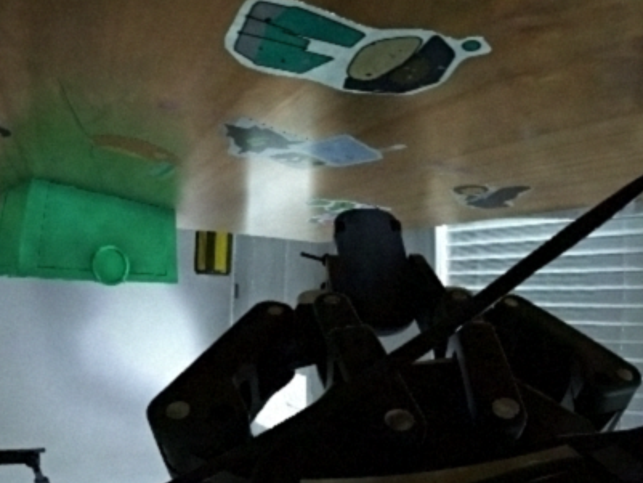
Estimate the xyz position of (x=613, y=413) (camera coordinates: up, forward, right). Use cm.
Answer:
(-4.6, 7.6, 8.3)

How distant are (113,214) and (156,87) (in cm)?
16.8

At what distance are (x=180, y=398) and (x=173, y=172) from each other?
14.6 cm

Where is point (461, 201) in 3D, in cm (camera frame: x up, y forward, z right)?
(2.8, 24.6, 9.6)

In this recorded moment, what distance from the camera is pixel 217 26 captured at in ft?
0.253

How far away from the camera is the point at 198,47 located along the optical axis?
85mm

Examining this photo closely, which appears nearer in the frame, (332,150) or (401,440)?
(401,440)

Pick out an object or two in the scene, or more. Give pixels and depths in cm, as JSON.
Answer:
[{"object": "green box", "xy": [90, 238], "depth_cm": 21.9}]

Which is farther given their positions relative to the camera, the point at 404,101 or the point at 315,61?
the point at 404,101

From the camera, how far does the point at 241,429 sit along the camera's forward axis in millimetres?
71

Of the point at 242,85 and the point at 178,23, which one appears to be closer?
the point at 178,23

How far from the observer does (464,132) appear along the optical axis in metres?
0.135

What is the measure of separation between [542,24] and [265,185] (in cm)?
17.8

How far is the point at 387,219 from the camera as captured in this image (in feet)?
0.594

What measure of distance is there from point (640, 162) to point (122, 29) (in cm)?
21.2

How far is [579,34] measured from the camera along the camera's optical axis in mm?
67

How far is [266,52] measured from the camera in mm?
89

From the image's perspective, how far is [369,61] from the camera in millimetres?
93
